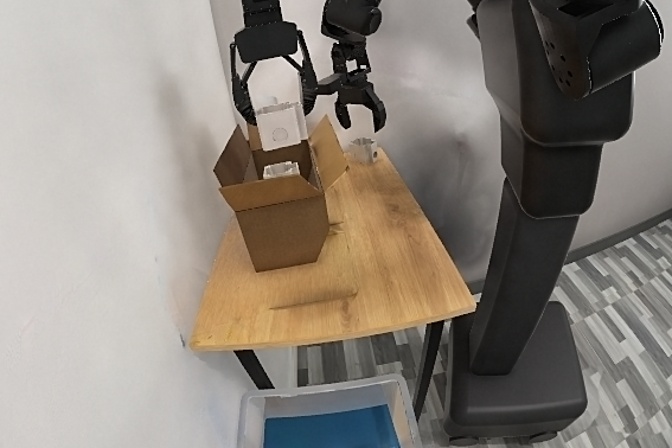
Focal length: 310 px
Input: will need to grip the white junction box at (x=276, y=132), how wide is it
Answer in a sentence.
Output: In reality, the white junction box at (x=276, y=132) is 69 millimetres wide.
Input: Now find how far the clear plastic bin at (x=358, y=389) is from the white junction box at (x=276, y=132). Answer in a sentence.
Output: As the crow flies, the white junction box at (x=276, y=132) to the clear plastic bin at (x=358, y=389) is 506 millimetres.
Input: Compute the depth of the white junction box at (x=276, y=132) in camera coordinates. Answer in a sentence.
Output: The white junction box at (x=276, y=132) is at a depth of 433 millimetres.
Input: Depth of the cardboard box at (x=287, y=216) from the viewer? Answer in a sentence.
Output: The cardboard box at (x=287, y=216) lies at roughly 471 millimetres from the camera.
